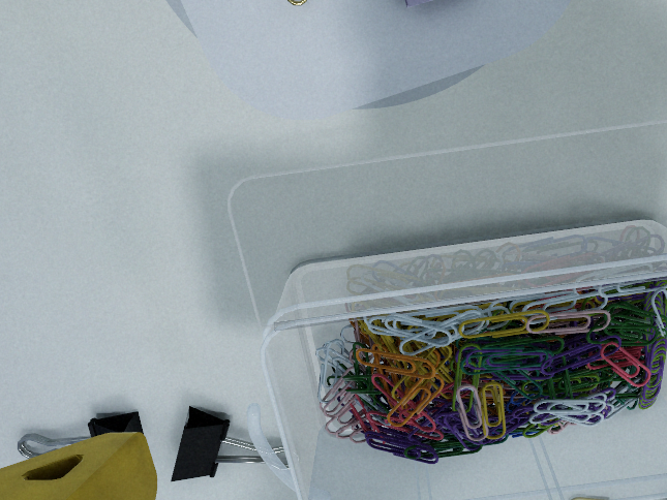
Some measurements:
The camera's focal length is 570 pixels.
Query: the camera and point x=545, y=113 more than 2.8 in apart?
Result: Yes.
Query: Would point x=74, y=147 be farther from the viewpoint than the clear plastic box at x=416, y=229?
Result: Yes.
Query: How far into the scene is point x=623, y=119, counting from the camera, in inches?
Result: 7 in.
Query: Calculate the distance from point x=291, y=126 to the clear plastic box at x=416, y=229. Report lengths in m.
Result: 0.06 m.
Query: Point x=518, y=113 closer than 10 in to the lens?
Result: Yes.
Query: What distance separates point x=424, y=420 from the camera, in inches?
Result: 8 in.
